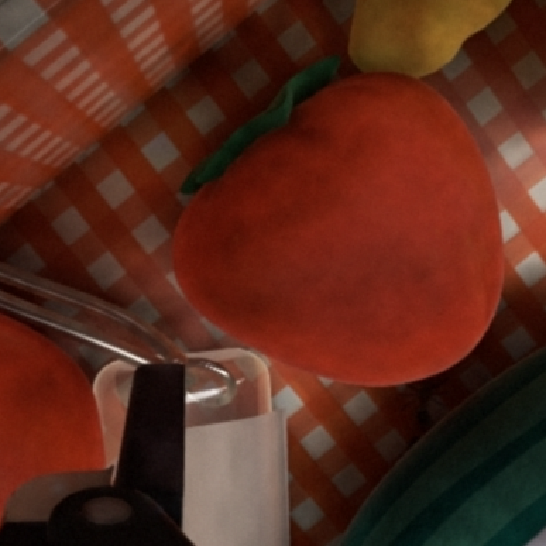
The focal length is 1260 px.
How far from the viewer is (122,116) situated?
8.51 inches

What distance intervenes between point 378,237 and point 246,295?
0.022 meters

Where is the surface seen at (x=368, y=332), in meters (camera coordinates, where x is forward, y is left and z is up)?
(0.195, -0.015, -0.009)

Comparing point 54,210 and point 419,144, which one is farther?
point 54,210

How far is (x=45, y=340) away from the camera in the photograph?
0.202m

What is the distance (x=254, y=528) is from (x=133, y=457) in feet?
0.311

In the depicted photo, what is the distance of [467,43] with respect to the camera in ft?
0.755

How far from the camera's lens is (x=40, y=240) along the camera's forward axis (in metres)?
0.223

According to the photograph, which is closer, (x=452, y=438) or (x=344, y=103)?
(x=344, y=103)

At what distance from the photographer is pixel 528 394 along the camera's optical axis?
217mm

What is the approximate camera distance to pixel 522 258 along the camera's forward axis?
9.56 inches

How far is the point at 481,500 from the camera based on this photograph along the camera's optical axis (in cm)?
20.8

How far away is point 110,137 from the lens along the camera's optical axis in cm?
22.2

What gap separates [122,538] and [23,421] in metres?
0.078

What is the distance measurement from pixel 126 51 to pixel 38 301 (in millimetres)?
71

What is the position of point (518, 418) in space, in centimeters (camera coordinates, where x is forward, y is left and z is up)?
(21.4, -4.1, -2.4)
